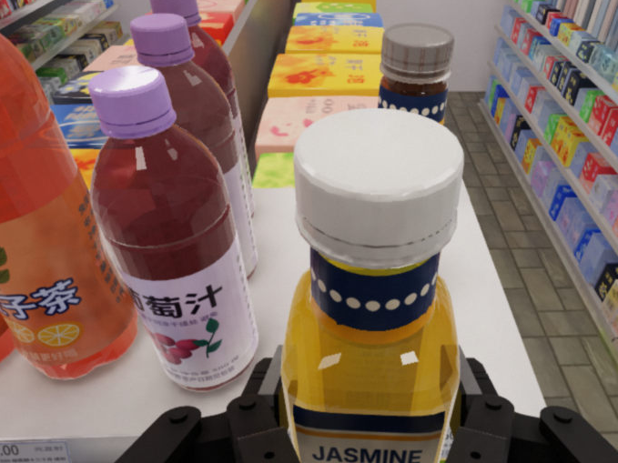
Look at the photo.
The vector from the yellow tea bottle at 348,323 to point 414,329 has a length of 20 millimetres.
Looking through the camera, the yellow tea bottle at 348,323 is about 125 millimetres away.
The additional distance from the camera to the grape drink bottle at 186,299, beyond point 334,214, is 151 millimetres.
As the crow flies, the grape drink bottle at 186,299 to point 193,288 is 8 millimetres.
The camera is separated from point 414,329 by 128 millimetres.
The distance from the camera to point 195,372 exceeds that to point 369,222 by 197 millimetres.
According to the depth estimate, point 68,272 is 279 millimetres from the camera.
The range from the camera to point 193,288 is 246 millimetres.
